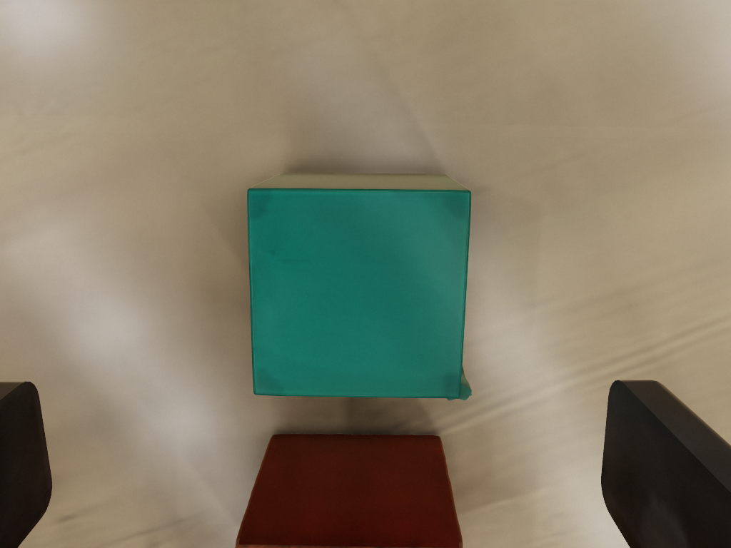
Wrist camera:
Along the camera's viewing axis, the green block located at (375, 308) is 124 mm out.
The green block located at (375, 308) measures 44 mm across.
